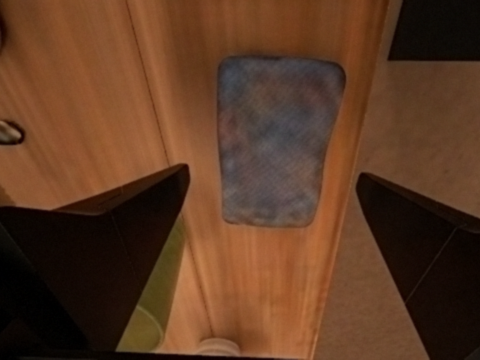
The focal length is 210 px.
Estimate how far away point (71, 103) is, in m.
0.142
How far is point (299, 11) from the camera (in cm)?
11.6
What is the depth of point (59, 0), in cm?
11.5
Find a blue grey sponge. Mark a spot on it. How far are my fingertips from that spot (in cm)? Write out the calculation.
Where the fingertips would meet: at (273, 177), depth: about 11.0 cm
Blue grey sponge: at (256, 138), depth: about 12.3 cm
Ahead = object depth - fingertip depth = 12.3 - 11.0 = 1.3 cm
Right of the fingertips: about -0.9 cm
Down from the fingertips: about -2.3 cm
Total distance = sqrt(ahead^2 + right^2 + down^2) = sqrt(1.3^2 + (-0.9)^2 + (-2.3)^2) = 2.8 cm
